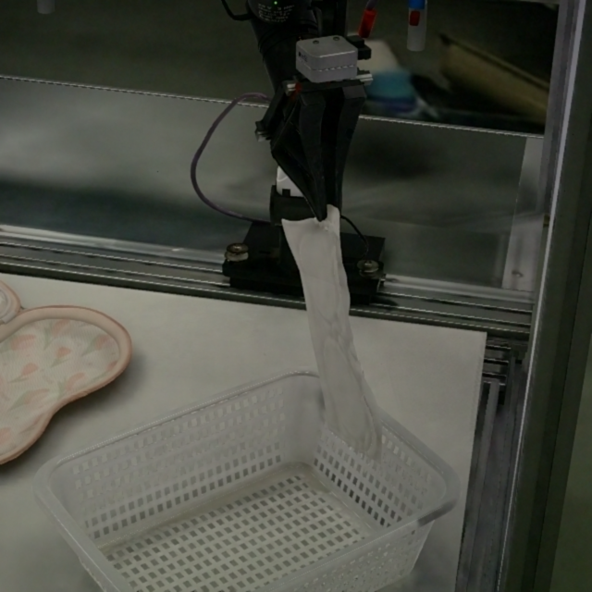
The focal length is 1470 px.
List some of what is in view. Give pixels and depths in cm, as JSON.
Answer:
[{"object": "white cloth", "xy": [346, 405], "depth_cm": 139.7}, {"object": "white plastic basket", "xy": [302, 406], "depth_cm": 155.3}]

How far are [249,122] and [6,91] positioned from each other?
401 millimetres

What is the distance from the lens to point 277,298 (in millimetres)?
1865

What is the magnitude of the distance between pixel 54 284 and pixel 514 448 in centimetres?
62.0

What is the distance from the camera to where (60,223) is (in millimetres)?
2002

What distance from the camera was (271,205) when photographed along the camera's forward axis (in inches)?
70.72

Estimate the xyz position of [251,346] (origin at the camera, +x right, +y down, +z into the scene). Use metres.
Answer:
(-0.054, 0.061, 1.769)

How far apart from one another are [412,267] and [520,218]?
210 mm

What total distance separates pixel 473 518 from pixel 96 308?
0.568m

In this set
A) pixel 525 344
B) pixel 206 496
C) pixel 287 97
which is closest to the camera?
pixel 287 97

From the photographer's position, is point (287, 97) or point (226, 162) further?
point (226, 162)

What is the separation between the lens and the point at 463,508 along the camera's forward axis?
1.528m

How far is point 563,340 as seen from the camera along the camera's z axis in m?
0.893

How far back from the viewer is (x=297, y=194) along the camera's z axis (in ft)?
5.781

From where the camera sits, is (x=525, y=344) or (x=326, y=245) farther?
(x=525, y=344)

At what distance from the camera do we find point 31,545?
1.462 m

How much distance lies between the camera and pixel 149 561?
1.442 m

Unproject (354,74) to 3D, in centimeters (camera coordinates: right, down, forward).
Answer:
(4.9, -18.4, 122.0)
